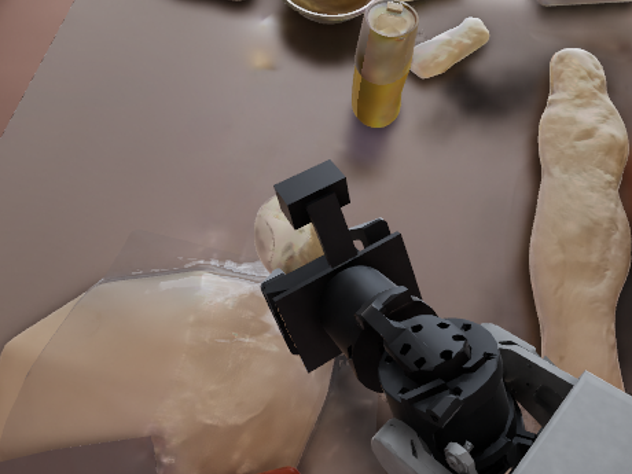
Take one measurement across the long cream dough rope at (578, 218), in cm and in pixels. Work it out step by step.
True span: about 11.4 cm
Opposite edges: (534, 217), (627, 221)
Span in pixels = sqrt((627 - 534)^2 + (221 - 217)^2) = 93 px
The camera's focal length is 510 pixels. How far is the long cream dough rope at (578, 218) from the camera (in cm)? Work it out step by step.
Distance = focal length * true span / span in pixels = 510 * 11.4 / 93 = 62.5 cm
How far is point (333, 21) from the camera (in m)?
0.71
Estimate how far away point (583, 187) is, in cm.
63.3
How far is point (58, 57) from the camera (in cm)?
67.7
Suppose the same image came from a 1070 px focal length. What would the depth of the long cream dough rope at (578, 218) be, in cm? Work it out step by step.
Distance = focal length * true span / span in pixels = 1070 * 11.4 / 93 = 131.2 cm
